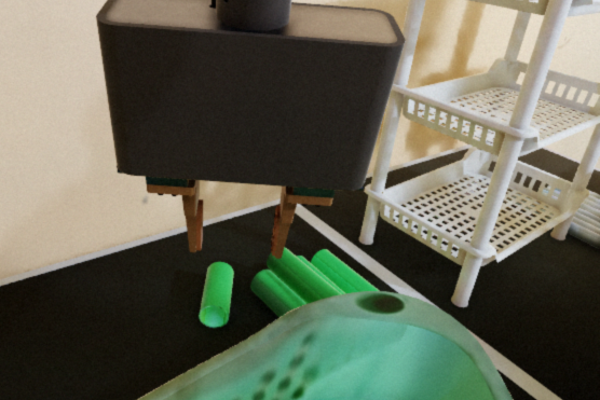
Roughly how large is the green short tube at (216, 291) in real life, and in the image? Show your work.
Real size ≈ 7.5 cm
Edges: (212, 327), (221, 262)
Size in the image = sqrt((221 - 212)^2 + (327 - 262)^2) = 66 px
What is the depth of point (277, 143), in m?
0.270
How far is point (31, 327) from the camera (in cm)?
52.0
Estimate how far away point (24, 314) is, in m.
0.535
